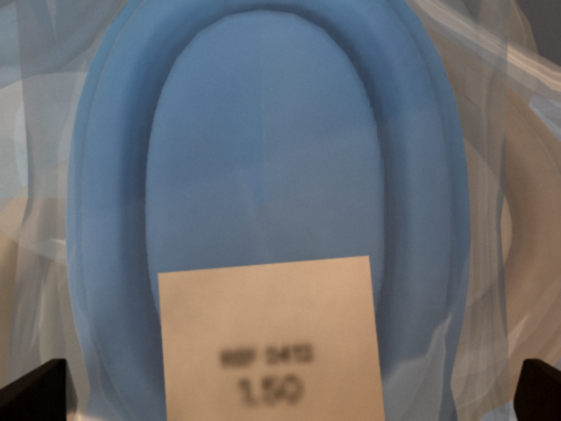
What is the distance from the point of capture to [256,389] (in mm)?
103

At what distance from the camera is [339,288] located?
0.105 m

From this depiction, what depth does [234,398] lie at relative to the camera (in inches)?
4.07

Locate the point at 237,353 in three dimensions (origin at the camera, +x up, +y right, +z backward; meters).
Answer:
(-0.031, -0.009, -0.104)

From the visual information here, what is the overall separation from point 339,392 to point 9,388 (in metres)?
0.064

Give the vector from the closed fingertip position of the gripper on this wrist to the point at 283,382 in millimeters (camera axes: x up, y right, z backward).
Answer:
(1, -2, 5)

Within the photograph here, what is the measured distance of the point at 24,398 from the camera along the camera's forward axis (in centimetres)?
8.9

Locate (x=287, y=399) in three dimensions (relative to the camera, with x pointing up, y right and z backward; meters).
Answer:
(-0.040, 0.001, -0.103)

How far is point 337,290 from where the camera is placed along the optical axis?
0.105 m

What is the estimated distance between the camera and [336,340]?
4.09 inches

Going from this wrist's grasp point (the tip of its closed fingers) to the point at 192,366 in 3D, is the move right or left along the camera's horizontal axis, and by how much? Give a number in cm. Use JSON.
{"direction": "left", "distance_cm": 2.2}

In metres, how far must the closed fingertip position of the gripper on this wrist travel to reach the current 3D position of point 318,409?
0.009

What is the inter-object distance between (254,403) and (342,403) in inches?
0.73

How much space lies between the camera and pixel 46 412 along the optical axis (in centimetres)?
9.8

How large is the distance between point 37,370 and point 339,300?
0.208 feet

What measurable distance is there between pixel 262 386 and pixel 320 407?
0.043ft

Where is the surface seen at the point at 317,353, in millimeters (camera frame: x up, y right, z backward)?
(-31, 8, -104)

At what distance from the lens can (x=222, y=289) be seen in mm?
105

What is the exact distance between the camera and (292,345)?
0.341 feet

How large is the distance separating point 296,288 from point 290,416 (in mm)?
27
